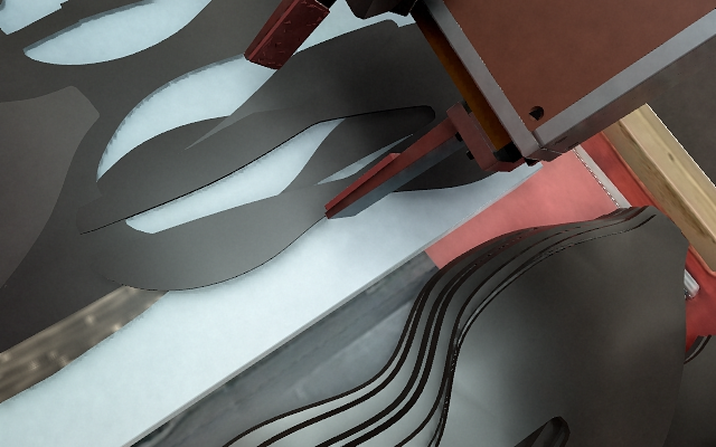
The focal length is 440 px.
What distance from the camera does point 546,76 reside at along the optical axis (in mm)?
134

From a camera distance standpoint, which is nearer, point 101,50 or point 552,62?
point 552,62

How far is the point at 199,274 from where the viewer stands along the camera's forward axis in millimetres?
217

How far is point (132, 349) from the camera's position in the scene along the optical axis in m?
0.21

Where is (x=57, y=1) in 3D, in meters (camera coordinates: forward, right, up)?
(0.259, -0.178, 0.132)

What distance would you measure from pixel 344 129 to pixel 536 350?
16.2cm

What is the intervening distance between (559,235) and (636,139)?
0.12m

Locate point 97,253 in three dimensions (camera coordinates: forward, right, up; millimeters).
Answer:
(214, -128, -15)

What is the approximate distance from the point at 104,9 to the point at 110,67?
41 millimetres

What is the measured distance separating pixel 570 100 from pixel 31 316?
0.787ft

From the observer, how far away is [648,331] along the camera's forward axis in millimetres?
241

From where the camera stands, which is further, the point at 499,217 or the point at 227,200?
the point at 499,217

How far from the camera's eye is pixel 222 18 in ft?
0.88

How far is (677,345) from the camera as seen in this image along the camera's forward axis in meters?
0.24

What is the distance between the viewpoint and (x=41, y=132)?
23.1 cm

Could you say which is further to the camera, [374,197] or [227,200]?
[227,200]

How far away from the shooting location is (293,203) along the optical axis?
23.6 centimetres
